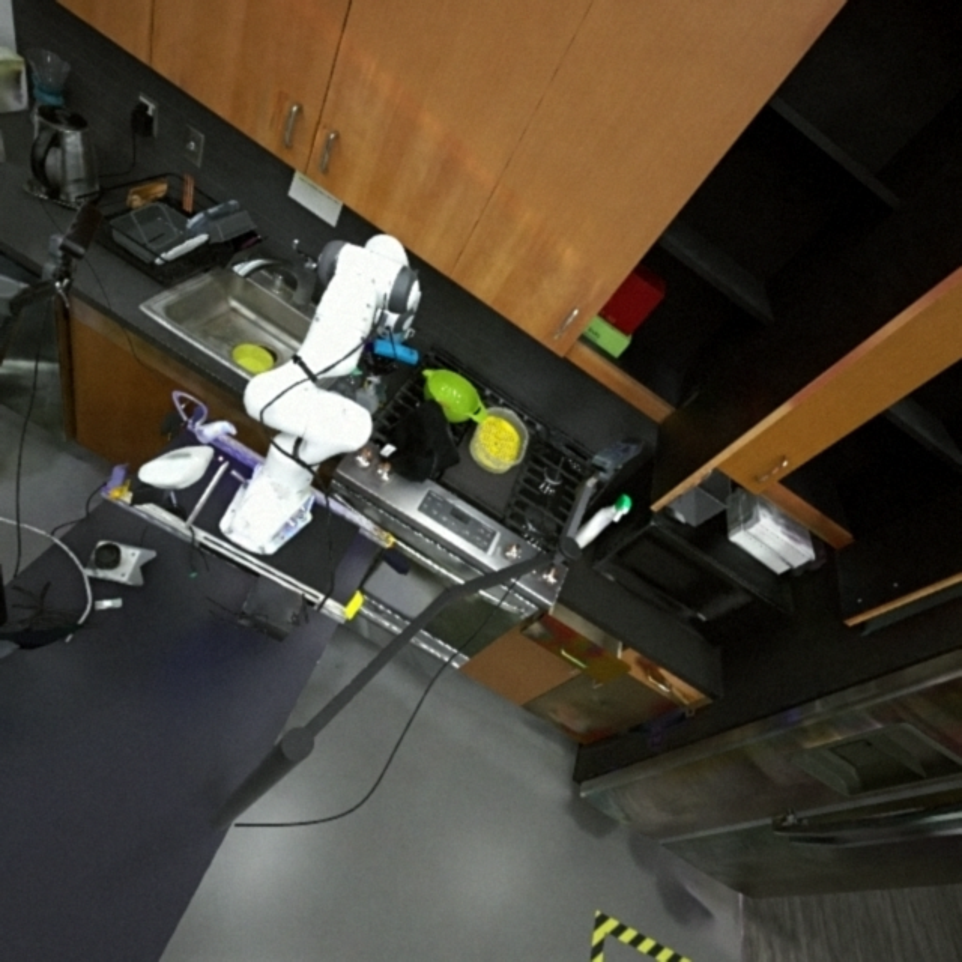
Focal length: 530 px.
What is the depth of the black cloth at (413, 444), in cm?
154.8
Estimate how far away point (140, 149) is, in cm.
182.1
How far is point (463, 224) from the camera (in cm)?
137.2
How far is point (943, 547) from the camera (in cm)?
132.4
